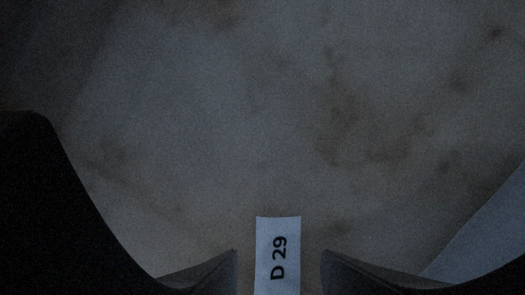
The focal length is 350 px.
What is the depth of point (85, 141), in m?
0.140
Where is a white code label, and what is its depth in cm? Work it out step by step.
Pixel: (273, 257)
Opposite edges: (255, 255), (300, 255)
Size in the image = 300 − 255 = 45 px
True size ≈ 1.8 cm
Distance from the camera = focal length × true size ÷ size in the image = 350 × 1.8 ÷ 45 = 14.0 cm
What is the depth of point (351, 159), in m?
0.141
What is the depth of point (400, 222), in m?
0.145
